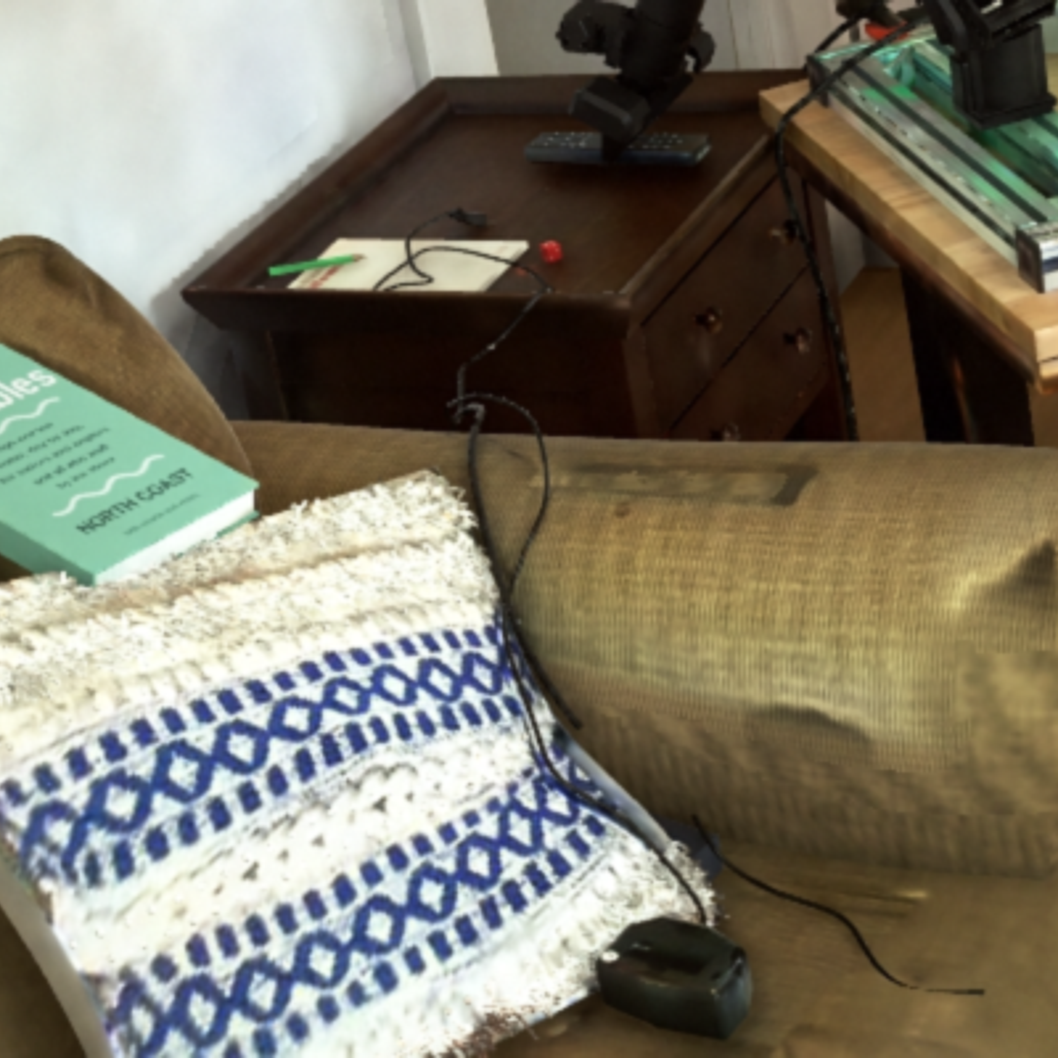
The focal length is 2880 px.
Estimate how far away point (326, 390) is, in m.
2.527
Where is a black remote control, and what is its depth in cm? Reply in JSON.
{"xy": [651, 152], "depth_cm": 259.4}
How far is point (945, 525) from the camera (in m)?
1.826
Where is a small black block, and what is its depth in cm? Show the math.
Pixel: (638, 966)
Opposite edges: (597, 957), (750, 991)
Size in the image = sqrt((750 - 597)**2 + (991 - 957)**2) = 157 px
Physical size ~ 9.7 cm
Distance = focal length * physical size / size in the image = 2880 * 9.7 / 157 = 177.9 cm
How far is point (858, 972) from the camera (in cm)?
177.2
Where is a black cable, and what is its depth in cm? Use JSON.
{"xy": [456, 212], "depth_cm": 255.4}
